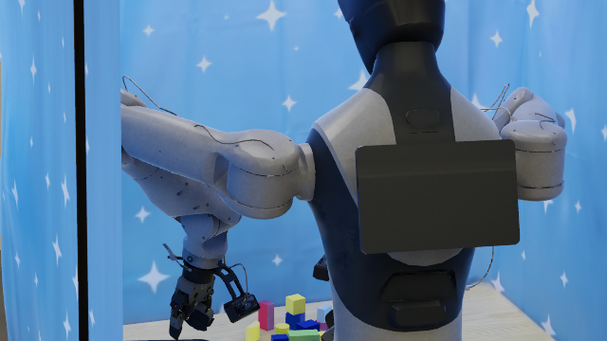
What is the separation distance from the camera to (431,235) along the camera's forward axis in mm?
3655

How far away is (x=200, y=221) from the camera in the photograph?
4.032 meters

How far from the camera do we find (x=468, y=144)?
12.067ft

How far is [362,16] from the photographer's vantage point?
12.343ft

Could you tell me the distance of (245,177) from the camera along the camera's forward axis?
12.172 feet

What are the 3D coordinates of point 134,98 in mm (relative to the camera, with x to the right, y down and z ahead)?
(-285, -122, 3832)

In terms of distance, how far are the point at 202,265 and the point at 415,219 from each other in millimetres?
575

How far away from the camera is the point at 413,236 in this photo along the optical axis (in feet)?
11.962

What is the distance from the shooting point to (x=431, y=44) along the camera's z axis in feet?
12.360

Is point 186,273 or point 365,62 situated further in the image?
point 186,273

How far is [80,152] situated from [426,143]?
0.578 m

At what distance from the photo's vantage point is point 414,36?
3737 millimetres

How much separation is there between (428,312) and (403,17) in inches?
19.29

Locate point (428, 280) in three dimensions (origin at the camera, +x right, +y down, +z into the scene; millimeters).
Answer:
(206, 183, 3767)

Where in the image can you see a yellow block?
[292, 303]

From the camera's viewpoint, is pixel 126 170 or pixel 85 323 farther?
pixel 126 170

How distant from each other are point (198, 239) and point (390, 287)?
17.63 inches

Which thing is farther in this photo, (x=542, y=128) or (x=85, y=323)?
(x=542, y=128)
